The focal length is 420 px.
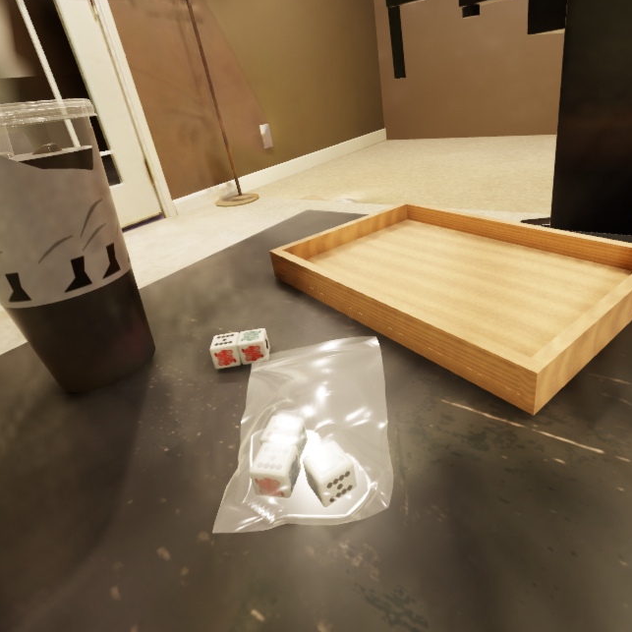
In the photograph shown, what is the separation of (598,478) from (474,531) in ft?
0.183

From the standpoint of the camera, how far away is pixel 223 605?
152mm

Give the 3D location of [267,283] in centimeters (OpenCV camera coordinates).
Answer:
(-3.9, -3.1, 37.3)

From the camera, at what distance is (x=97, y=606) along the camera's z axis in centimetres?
16.1

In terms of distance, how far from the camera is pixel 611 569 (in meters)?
0.133

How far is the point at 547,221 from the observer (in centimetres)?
110.5

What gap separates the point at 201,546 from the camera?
17.2 cm

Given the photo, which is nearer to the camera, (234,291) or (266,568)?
(266,568)

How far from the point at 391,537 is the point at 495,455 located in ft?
0.188

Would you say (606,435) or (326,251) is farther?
(326,251)

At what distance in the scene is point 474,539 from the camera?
151mm

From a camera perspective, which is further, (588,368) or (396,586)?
(588,368)

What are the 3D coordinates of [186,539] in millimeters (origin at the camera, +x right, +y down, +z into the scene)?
(-48, 85, 176)

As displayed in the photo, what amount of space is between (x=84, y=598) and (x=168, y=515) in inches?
1.36

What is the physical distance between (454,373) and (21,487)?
21.8 cm

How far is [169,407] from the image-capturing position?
249 millimetres

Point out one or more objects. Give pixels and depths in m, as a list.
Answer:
- patterned cup [18, 199]: 0.212 m
- clear packet [299, 431]: 0.191 m
- wooden tray wall [298, 249]: 0.377 m

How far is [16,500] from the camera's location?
212mm
